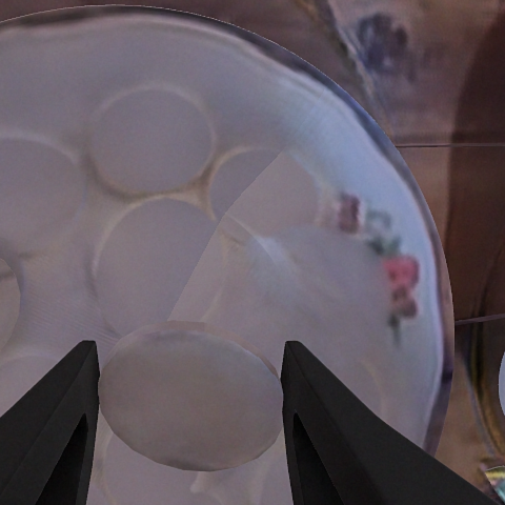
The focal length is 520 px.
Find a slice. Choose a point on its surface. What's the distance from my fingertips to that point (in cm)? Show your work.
Where the fingertips would meet: pixel (191, 362), depth ≈ 11.2 cm
Slice: pixel (149, 400), depth ≈ 11.1 cm
Ahead = object depth - fingertip depth = 11.1 - 11.2 = -0.1 cm
Right of the fingertips ≈ -0.9 cm
Down from the fingertips ≈ 0.8 cm
Straight-line distance = √(ahead² + right² + down²) = √((-0.1)² + (-0.9)² + 0.8²) = 1.2 cm
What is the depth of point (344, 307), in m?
0.20
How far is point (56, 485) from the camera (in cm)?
9.3
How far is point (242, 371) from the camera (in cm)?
10.7
